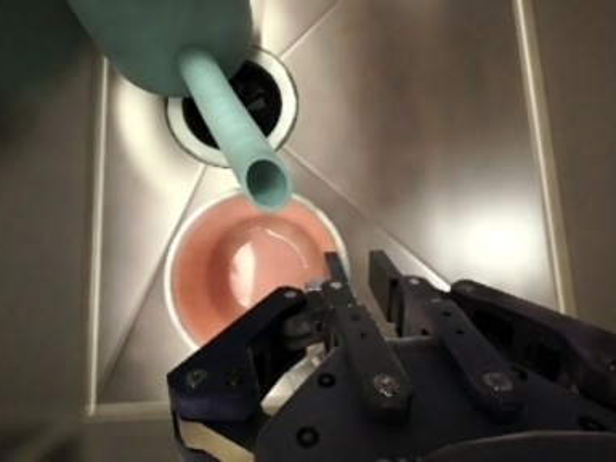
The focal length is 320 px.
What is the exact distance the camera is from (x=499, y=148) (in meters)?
0.285

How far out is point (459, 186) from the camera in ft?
0.918

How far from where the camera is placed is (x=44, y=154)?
0.682 ft

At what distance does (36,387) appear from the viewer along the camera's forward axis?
194 mm

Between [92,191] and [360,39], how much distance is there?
0.270 meters

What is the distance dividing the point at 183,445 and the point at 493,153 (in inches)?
12.05

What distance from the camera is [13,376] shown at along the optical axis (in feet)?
0.586

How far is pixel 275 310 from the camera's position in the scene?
0.109 meters

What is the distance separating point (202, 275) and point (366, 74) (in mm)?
225

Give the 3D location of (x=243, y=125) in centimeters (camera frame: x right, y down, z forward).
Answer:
(-2.0, -3.3, 9.8)

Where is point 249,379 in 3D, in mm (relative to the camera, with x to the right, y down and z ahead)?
(-15, 37, 79)

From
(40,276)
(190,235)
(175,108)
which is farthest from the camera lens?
(175,108)

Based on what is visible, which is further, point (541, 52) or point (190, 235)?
point (541, 52)

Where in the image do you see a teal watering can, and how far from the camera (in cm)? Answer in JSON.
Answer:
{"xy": [154, 42], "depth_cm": 20.7}

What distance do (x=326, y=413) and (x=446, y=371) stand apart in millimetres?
35

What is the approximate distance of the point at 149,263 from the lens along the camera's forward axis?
0.845 feet

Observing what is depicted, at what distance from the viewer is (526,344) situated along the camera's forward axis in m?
0.106

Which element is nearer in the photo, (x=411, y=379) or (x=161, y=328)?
(x=411, y=379)
